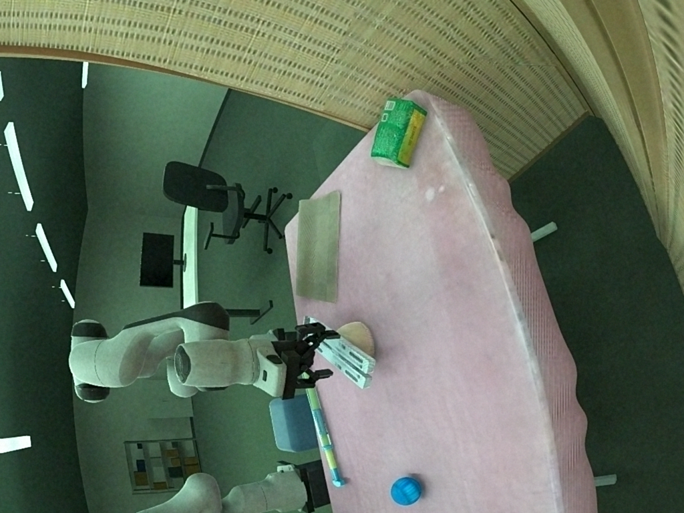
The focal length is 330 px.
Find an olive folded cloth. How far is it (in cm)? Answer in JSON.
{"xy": [324, 223], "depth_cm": 95.7}
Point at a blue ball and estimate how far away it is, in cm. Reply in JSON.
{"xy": [406, 485], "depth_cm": 54.9}
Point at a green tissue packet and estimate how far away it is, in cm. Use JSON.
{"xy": [405, 126], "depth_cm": 64.1}
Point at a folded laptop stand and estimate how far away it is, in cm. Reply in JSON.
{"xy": [363, 364], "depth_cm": 64.6}
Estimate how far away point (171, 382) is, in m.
0.897
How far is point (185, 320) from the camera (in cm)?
61.3
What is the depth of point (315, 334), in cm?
68.4
